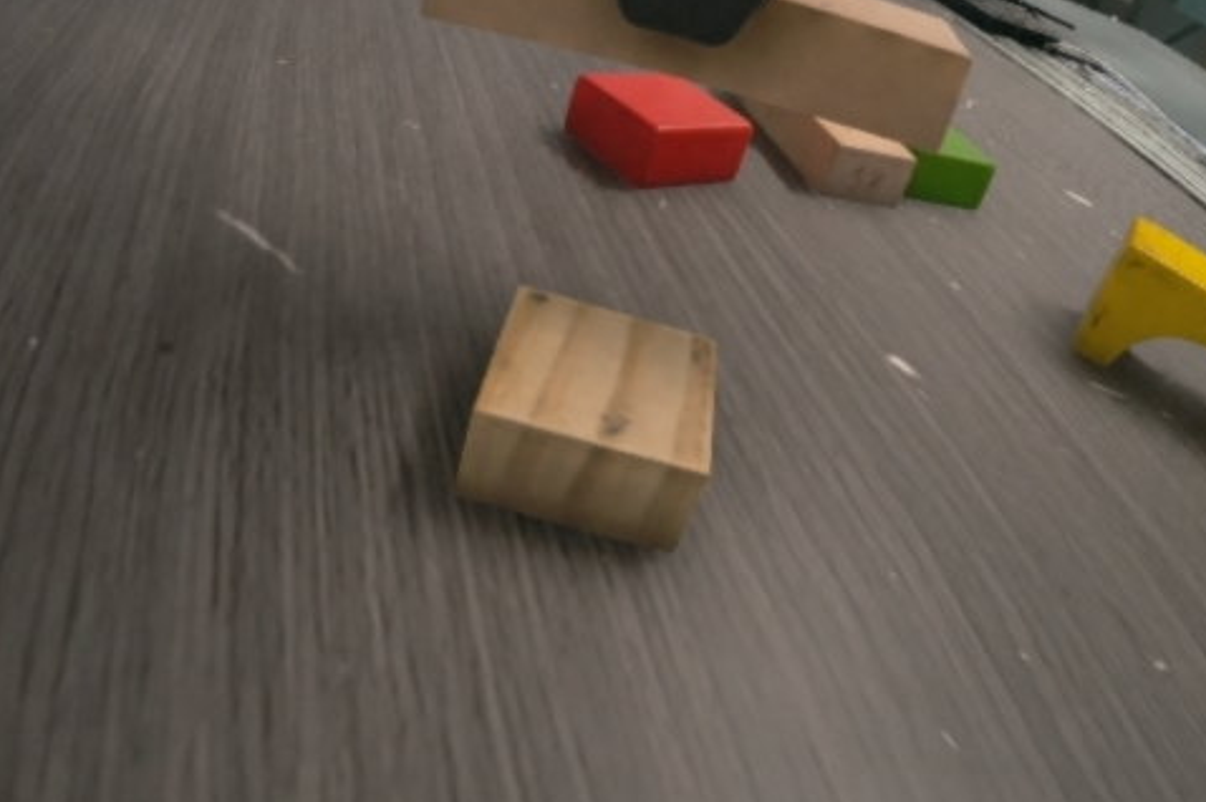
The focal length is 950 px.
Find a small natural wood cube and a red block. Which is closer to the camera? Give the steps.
Small natural wood cube: at (614, 455), depth ≈ 11.0 cm
Red block: at (674, 139), depth ≈ 19.8 cm
Compare the depths: 11.0 < 19.8
Answer: small natural wood cube
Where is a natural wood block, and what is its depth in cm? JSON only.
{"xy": [798, 66], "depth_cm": 12.1}
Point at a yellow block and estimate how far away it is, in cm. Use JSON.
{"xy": [1184, 298], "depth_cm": 17.6}
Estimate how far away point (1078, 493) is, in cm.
15.1
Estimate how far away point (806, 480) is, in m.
0.136
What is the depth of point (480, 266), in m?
0.162
